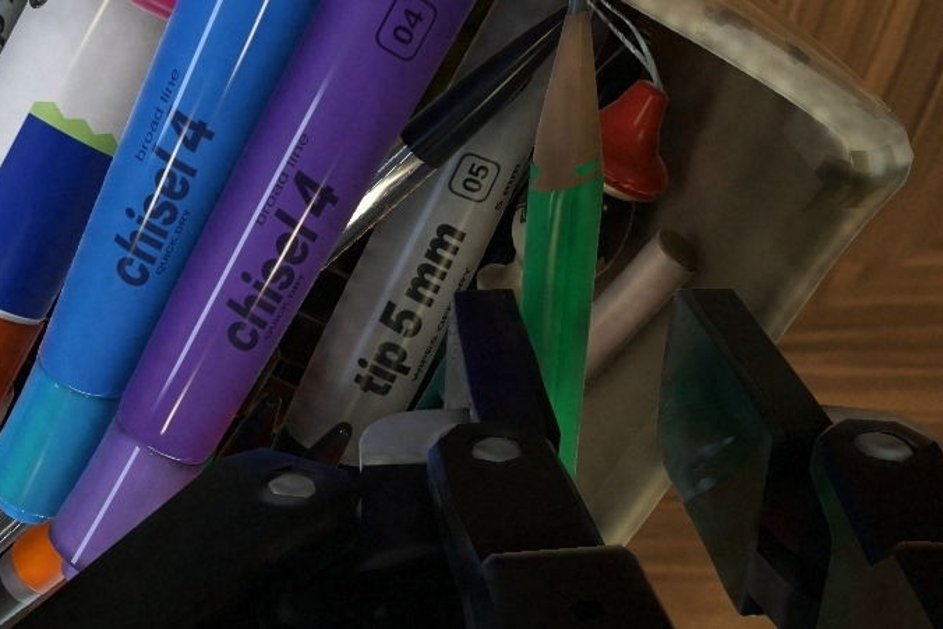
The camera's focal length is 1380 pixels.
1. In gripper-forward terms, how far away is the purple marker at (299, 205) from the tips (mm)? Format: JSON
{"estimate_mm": 32}
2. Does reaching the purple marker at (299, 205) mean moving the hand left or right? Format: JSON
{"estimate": "left"}
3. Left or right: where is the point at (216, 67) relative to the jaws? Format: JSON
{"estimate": "left"}
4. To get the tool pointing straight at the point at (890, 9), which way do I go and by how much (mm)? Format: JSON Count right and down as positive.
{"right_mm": 76, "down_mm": -19}
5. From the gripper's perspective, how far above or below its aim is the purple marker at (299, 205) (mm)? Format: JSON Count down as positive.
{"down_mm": -9}
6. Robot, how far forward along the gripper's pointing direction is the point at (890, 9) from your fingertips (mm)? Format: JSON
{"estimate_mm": 111}
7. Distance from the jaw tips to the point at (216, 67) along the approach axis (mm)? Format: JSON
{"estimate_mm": 37}
